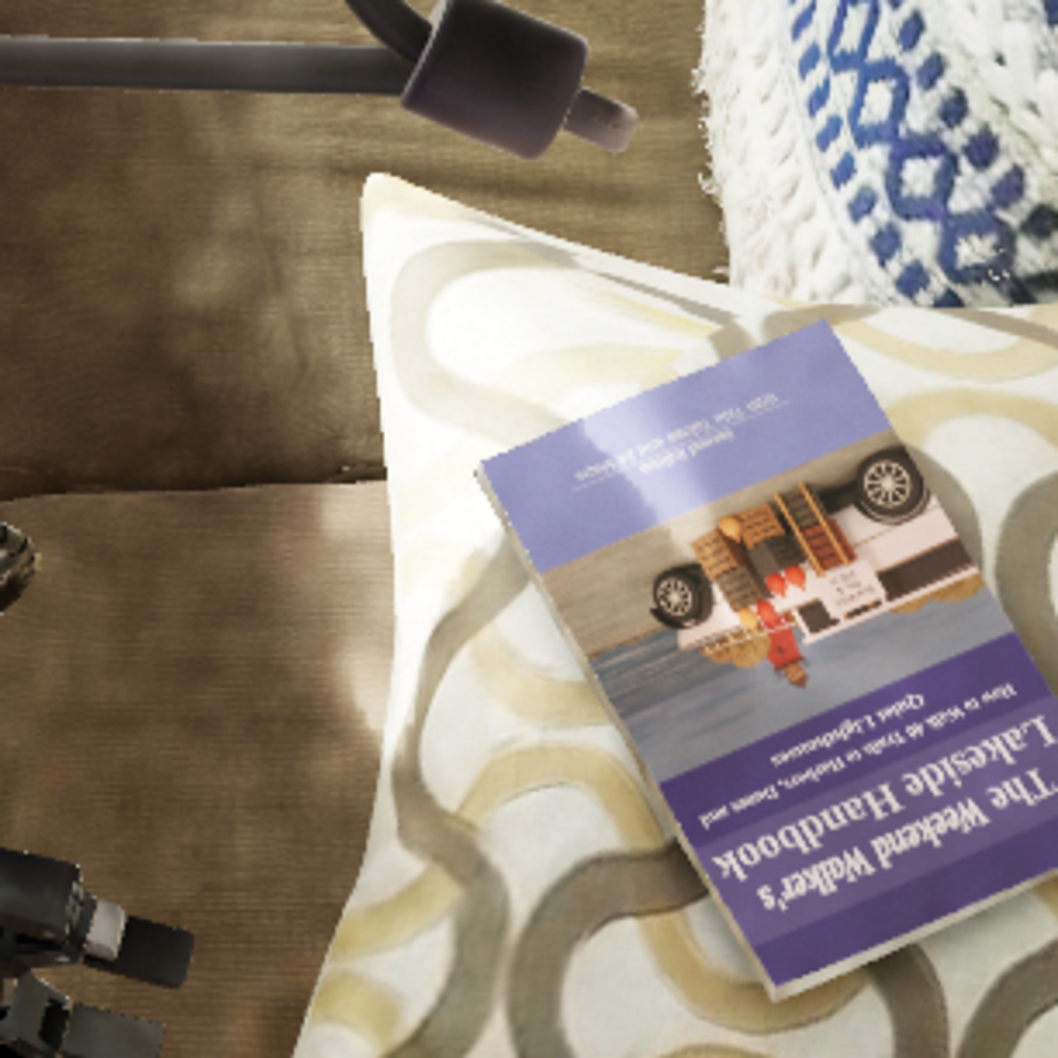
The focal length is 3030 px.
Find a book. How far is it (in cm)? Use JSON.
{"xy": [907, 713], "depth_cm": 113.1}
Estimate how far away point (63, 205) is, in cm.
151.8
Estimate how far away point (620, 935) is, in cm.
111.1
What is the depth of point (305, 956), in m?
1.33
